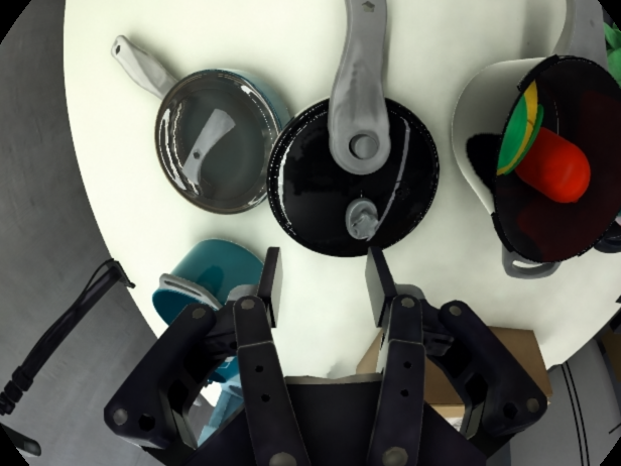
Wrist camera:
Q1. how far away is the black cookware at pixel column 360, row 175 from the camera in this shot
In centimetres, please. No need to be exact. Return JSON.
A1. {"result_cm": 15}

Q2. Tell me the distance from the camera to the spot at pixel column 464, row 124. In centimetres, please. No need to be exact. Return JSON.
A2. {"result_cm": 12}

Q3. What distance separates the teal frying pan at pixel column 150, row 72 from the camera, in centimetres? No need to be exact. Return JSON.
A3. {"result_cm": 14}

Q4. How far does the spot at pixel column 185, row 336 lie from the point of view of this shot, in centimetres? No need to be exact. Return JSON.
A4. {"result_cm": 7}

Q5. So how far is the black cookware at pixel column 360, row 175 from the spot at pixel column 464, row 124, in centimetres? No need to be exact. Return JSON.
A5. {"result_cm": 7}

Q6. Is the spot at pixel column 194, row 0 less than 6 centimeters away from where the picture was taken? Return JSON.
A6. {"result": false}

Q7. Compute the depth of the spot at pixel column 276, row 228 in camera coordinates. In centimetres, please. No need to be exact. Return JSON.
A7. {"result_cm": 24}

